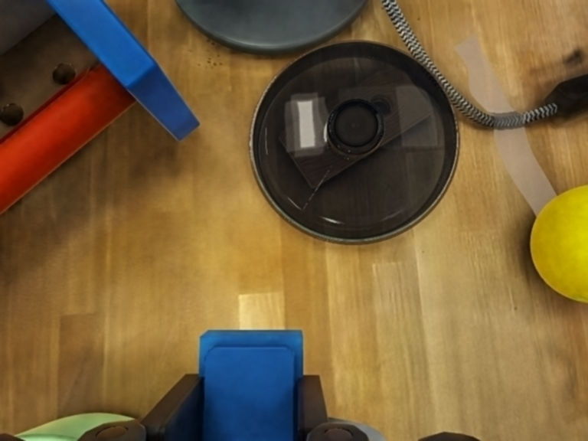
Operator: Relative to the gripper, where exactly is the pot lid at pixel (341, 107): left/right, above/below, ahead/behind?
[A] right by 37 millimetres; up by 125 millimetres; forward by 54 millimetres [B] right by 37 millimetres; down by 125 millimetres; forward by 54 millimetres [C] left by 37 millimetres; up by 125 millimetres; forward by 54 millimetres [D] left by 37 millimetres; down by 125 millimetres; forward by 54 millimetres
Robot: A
Operator: Relative to the gripper, where exactly is the lamp cable at pixel (571, 94): left/right, above/below, ahead/behind?
[A] right by 173 millimetres; down by 142 millimetres; forward by 73 millimetres [B] left by 173 millimetres; down by 142 millimetres; forward by 73 millimetres [C] left by 173 millimetres; up by 142 millimetres; forward by 73 millimetres [D] right by 173 millimetres; up by 142 millimetres; forward by 73 millimetres
Robot: D
